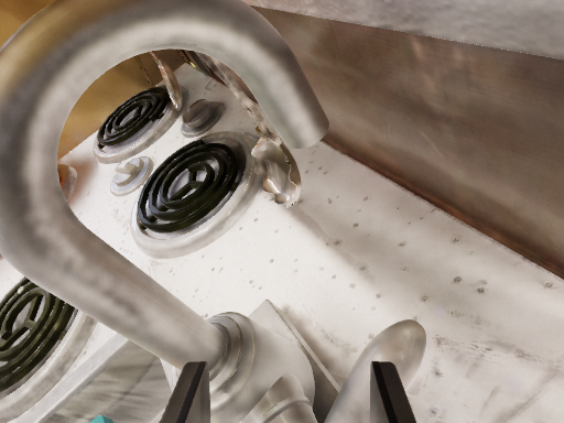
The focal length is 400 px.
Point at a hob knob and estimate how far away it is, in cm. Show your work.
Pixel: (125, 174)
Edge pixels: (114, 183), (139, 158)
Apparent size = √((139 - 114)² + (183 - 158)²) = 35 px
True size ≈ 3.5 cm
Depth = focal length × true size / apparent size = 400 × 3.5 / 35 = 40.0 cm
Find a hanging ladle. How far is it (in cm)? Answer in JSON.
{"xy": [274, 177], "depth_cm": 21.3}
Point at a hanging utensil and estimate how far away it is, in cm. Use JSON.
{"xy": [172, 80], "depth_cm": 32.4}
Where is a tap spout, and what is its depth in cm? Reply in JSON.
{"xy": [136, 18], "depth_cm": 9.1}
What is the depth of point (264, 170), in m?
0.214
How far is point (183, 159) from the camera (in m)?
0.372
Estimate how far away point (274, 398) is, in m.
0.151
